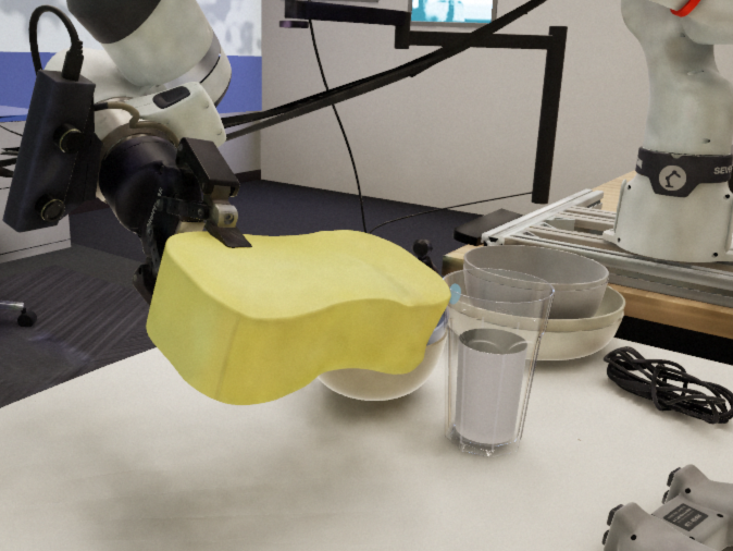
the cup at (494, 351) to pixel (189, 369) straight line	26 cm
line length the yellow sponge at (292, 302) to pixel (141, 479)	23 cm
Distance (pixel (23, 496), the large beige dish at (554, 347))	54 cm
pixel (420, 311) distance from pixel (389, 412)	20 cm
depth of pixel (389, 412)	71 cm
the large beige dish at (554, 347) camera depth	81 cm
